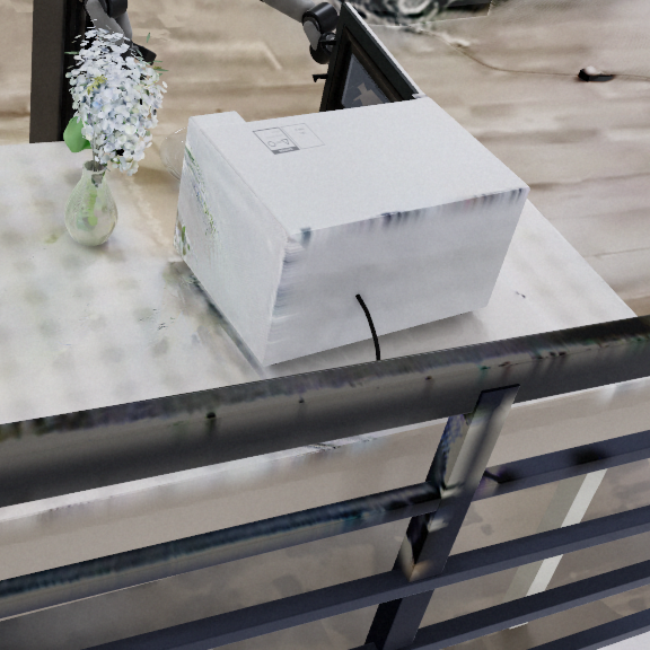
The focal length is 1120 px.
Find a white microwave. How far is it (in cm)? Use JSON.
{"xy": [288, 260], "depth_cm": 153.5}
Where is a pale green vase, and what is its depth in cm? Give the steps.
Location: (89, 205)
Edge pixels: (79, 242), (106, 179)
Span in pixels = sqrt((106 - 79)^2 + (242 - 179)^2) = 69 px
True span ≈ 11.5 cm
Depth = focal length * true span / span in pixels = 1120 * 11.5 / 69 = 186.7 cm
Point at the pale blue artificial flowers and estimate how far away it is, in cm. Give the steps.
Location: (137, 107)
Edge pixels: (111, 161), (118, 32)
Span in pixels = sqrt((118 - 111)^2 + (161 - 32)^2) = 129 px
True span ≈ 19.6 cm
Depth = focal length * true span / span in pixels = 1120 * 19.6 / 129 = 170.2 cm
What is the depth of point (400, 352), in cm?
178.5
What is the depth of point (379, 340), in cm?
179.8
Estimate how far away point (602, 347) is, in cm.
144.5
